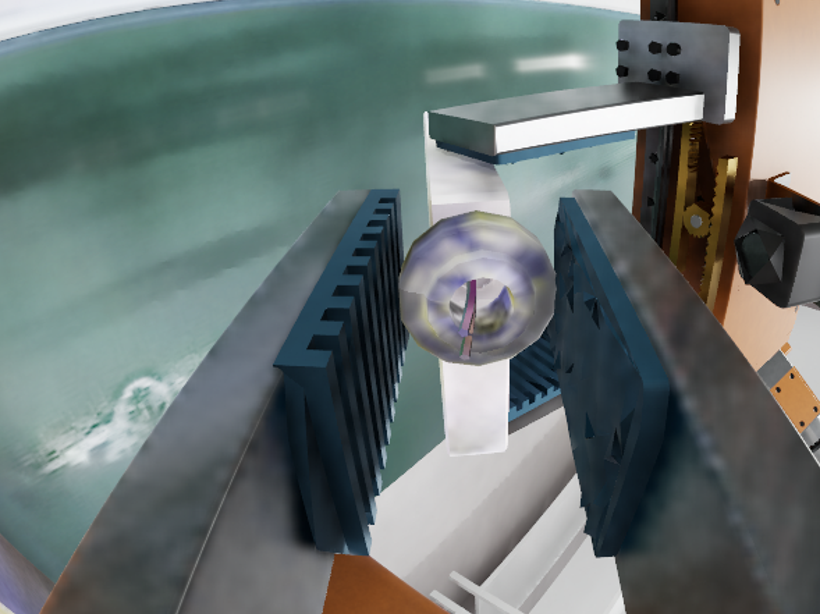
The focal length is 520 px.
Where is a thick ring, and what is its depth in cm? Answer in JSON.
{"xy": [474, 242], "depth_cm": 6.6}
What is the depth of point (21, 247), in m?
0.125
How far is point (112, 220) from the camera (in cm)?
15.1
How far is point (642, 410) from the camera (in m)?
0.034
